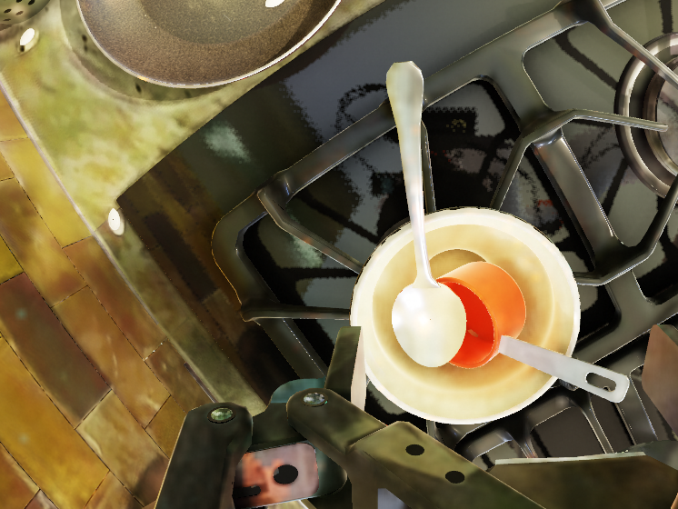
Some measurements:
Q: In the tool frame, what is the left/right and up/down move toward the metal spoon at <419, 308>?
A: left 2.2 centimeters / down 3.9 centimeters
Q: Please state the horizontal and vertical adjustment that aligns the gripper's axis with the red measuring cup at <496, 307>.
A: right 1.7 centimeters / down 3.2 centimeters
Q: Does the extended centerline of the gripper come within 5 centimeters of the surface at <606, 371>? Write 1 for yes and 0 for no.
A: 0
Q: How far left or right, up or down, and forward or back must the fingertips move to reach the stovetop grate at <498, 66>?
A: right 2.8 centimeters / up 9.2 centimeters / forward 19.4 centimeters
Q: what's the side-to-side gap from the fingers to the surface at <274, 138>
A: left 11.7 centimeters
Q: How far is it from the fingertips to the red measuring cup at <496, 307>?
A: around 11.2 centimeters
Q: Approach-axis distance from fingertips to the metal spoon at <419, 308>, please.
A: around 12.2 centimeters
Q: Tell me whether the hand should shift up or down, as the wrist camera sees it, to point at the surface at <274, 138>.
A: up
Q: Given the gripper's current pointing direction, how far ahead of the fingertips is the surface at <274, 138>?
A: around 22.2 centimeters
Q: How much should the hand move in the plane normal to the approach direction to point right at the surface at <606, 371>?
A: right 6.9 centimeters / down 5.3 centimeters
